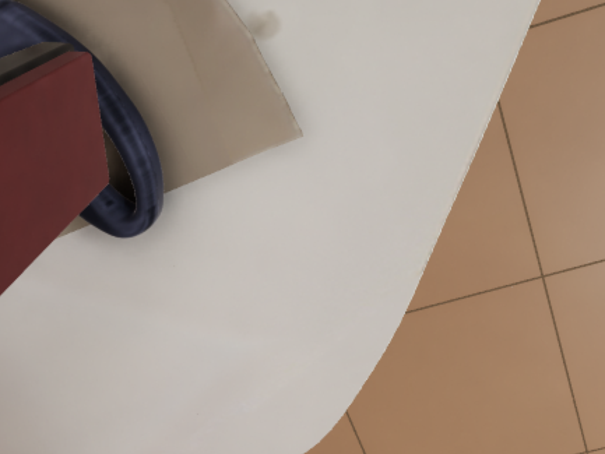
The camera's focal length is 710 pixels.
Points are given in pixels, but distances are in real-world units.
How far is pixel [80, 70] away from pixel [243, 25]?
About 13.5 centimeters.
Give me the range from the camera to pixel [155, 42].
About 24.1 centimeters.
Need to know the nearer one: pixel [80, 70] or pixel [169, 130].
Pixel [80, 70].
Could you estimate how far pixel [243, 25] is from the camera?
About 23.4 centimeters.
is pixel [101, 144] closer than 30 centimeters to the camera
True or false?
True.
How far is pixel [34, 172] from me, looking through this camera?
About 9.5 centimeters.
